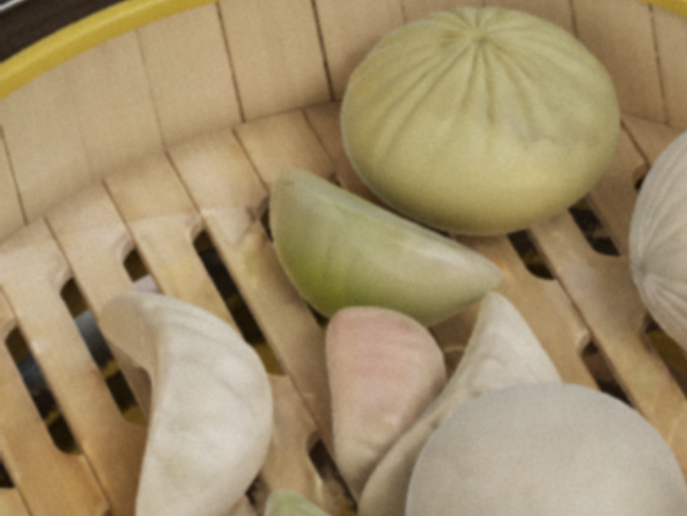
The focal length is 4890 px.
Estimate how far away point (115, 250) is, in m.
0.963
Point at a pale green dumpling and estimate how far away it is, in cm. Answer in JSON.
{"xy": [423, 275], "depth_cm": 92.3}
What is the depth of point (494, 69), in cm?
93.4
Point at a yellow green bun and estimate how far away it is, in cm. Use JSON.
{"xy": [527, 122], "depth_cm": 93.2}
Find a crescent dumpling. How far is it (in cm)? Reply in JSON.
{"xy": [162, 335], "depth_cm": 90.0}
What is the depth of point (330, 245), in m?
0.926
